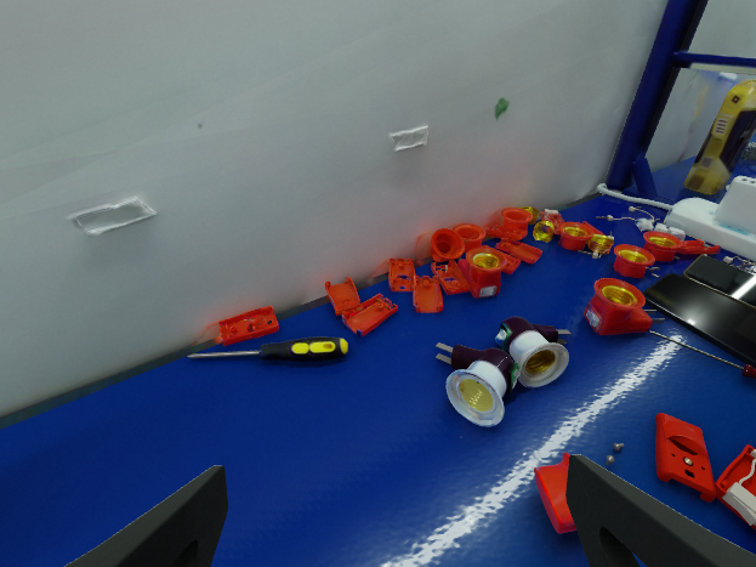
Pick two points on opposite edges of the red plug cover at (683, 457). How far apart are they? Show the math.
Actual span ≈ 3.5 cm
Edges: (656, 463), (707, 453)
Span in pixels = sqrt((707 - 656)^2 + (463 - 453)^2) = 52 px
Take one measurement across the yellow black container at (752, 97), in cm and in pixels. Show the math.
Actual span ≈ 6.3 cm
Edges: (712, 126), (747, 145)
Span in pixels = sqrt((747 - 712)^2 + (145 - 126)^2) = 40 px
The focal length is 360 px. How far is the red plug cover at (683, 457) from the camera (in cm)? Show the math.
Depth = focal length * actual span / span in pixels = 360 * 3.5 / 52 = 24.2 cm
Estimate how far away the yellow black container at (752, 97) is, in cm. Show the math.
Depth = focal length * actual span / span in pixels = 360 * 6.3 / 40 = 56.7 cm
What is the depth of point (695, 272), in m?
0.431
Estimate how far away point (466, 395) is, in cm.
28.9
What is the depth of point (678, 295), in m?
0.401
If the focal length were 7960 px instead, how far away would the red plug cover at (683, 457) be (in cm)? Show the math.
Depth = focal length * actual span / span in pixels = 7960 * 3.5 / 52 = 535.8 cm
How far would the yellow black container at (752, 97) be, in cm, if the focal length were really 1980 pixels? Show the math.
Depth = focal length * actual span / span in pixels = 1980 * 6.3 / 40 = 311.9 cm
